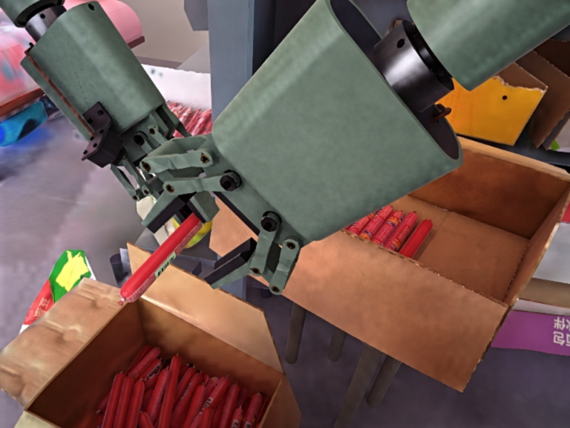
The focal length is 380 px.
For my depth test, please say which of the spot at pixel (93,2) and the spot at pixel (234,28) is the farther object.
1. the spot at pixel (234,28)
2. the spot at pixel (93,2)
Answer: 1.
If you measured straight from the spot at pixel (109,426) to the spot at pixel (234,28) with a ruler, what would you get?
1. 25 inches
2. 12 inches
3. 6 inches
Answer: 1.
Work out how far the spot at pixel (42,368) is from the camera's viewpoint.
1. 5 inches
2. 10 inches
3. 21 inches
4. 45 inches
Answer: 3.
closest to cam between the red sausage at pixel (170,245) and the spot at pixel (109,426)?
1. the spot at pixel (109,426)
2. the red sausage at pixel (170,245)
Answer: 2.
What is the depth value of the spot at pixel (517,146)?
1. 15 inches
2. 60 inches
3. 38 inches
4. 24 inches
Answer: 4.
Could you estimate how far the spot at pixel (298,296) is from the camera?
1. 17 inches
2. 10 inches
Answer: 1.
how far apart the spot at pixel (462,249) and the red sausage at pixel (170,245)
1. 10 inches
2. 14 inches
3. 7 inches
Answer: 2.
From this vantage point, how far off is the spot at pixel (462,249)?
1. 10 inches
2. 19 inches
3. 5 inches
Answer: 2.
